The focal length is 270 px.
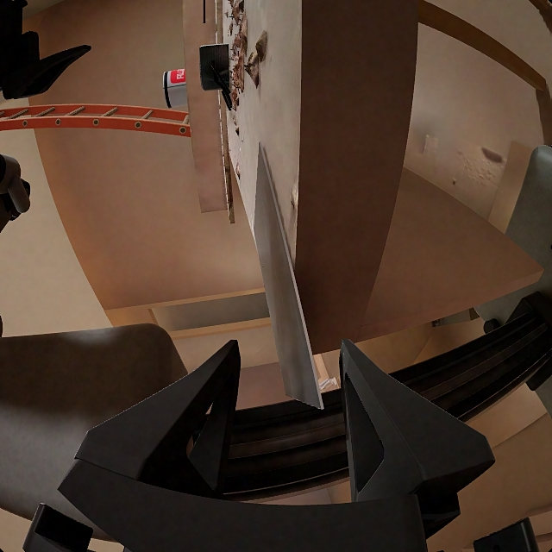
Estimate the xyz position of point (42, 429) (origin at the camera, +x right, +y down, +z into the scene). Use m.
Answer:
(-0.154, 0.102, 0.107)

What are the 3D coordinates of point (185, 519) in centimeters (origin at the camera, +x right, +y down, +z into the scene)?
(-1.5, 4.1, 3.0)

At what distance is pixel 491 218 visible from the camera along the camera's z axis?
0.643 metres

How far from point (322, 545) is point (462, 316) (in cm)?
89.0

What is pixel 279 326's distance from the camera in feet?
0.494

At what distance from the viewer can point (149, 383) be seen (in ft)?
0.495

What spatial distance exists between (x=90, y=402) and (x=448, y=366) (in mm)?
382

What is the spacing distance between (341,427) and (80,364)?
0.775 feet

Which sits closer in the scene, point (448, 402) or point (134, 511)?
point (134, 511)

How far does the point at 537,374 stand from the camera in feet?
1.019

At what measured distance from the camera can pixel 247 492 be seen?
0.190 metres

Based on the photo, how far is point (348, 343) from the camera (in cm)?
10.2

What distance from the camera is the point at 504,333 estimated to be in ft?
0.982

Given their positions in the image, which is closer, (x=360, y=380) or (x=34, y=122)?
(x=360, y=380)

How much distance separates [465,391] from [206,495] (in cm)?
33.2

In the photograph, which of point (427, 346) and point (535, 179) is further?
point (427, 346)

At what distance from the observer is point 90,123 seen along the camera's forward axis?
98.6cm

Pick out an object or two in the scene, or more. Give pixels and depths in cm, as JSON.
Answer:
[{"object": "dark grey scraper plate", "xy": [274, 259], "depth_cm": 13.5}, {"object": "dark grey tape measure", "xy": [216, 66], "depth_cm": 28.1}, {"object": "orange ladder", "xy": [90, 121], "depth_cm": 97.6}]
